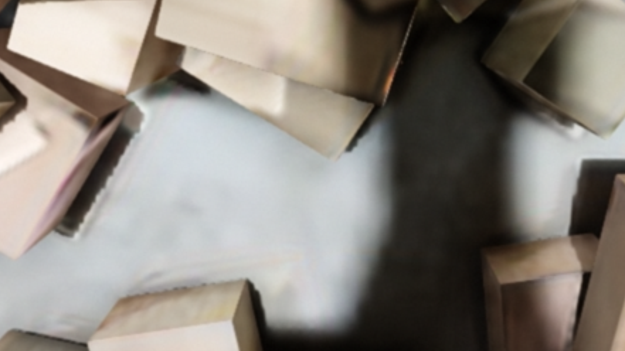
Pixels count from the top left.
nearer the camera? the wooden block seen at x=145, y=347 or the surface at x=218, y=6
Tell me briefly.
That's the surface at x=218, y=6.
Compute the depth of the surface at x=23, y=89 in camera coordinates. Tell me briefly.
It's about 9.0 centimetres away.
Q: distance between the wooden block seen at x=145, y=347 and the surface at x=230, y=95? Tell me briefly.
That's roughly 4.7 centimetres.
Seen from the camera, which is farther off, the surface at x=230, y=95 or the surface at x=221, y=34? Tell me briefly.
the surface at x=230, y=95
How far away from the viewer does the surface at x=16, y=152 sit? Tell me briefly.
9.3 centimetres, roughly.
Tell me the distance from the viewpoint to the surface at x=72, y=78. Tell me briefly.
The surface at x=72, y=78 sits about 9.8 centimetres away.
